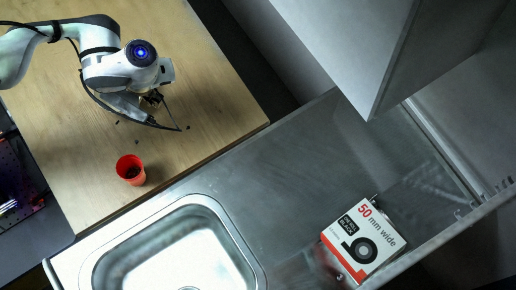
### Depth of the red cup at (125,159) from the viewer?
1.7 meters

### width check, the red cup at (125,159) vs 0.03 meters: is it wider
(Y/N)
Y

